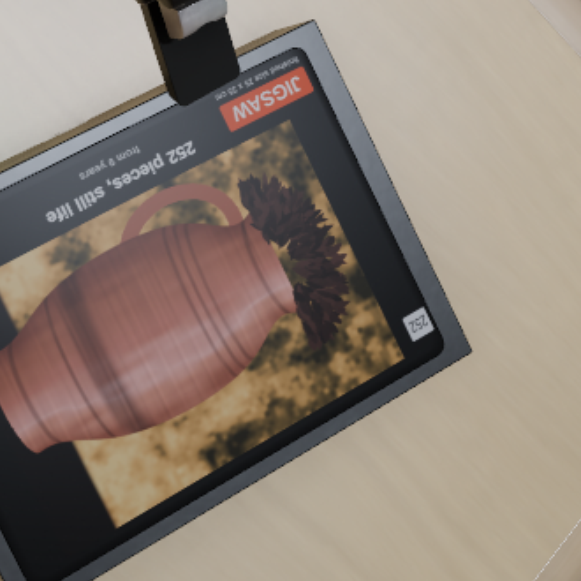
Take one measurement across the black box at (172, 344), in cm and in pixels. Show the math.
True size ≈ 14.7 cm
Opposite edges: (66, 132), (245, 489)
Apparent size = √((245 - 66)² + (489 - 132)²) = 399 px
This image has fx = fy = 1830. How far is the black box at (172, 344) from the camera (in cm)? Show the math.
Depth = focal length × true size / apparent size = 1830 × 14.7 / 399 = 67.4 cm
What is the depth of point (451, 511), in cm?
76.7
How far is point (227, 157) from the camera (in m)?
0.683
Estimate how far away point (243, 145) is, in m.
0.686
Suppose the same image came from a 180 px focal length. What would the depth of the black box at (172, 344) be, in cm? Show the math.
Depth = focal length × true size / apparent size = 180 × 14.7 / 399 = 6.6 cm
